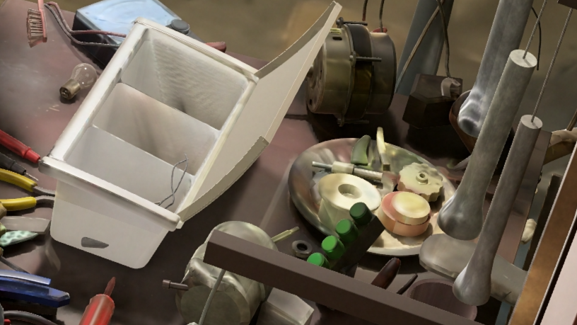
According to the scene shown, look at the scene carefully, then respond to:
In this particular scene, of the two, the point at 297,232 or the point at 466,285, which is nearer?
the point at 466,285

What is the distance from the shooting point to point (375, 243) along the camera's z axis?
206.8cm

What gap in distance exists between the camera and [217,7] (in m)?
3.251

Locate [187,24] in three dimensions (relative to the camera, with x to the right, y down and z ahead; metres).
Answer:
(-0.104, -0.141, 2.221)

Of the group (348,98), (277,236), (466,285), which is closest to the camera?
(466,285)

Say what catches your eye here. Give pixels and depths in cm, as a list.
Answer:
- push button switch (353, 248): 195.4 cm
- red brush (36, 17): 190.1 cm
- motor (340, 71): 214.6 cm

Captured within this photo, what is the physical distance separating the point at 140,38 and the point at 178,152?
0.383ft

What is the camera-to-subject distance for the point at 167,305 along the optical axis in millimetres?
1942

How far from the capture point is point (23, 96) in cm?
213.2

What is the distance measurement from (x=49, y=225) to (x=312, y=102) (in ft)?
1.114

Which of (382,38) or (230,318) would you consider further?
(382,38)

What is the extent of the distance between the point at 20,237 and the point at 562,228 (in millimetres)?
492

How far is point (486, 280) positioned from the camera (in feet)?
6.050

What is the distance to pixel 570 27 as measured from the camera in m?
3.415

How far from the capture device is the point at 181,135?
2.056 metres

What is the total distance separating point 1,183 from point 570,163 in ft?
1.835

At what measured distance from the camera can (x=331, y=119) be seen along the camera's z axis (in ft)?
7.254

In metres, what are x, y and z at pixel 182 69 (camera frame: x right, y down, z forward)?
(-0.103, -0.090, 2.113)
